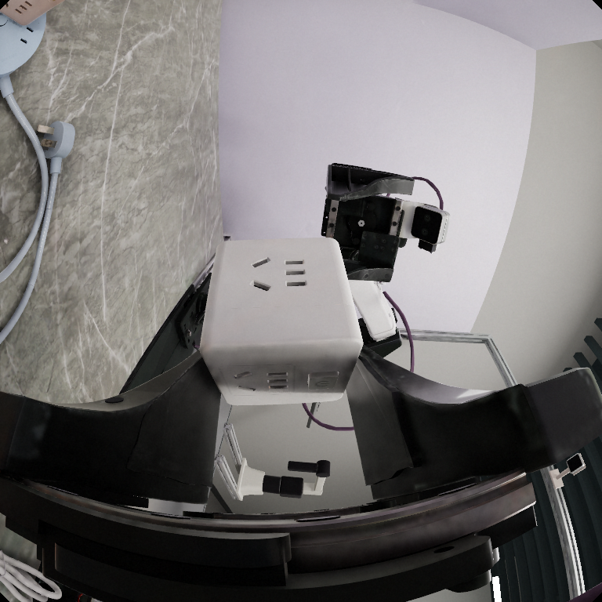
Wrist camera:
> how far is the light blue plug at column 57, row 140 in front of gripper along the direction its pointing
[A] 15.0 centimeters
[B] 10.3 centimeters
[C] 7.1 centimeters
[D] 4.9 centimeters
A
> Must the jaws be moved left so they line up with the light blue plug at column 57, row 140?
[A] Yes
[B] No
A
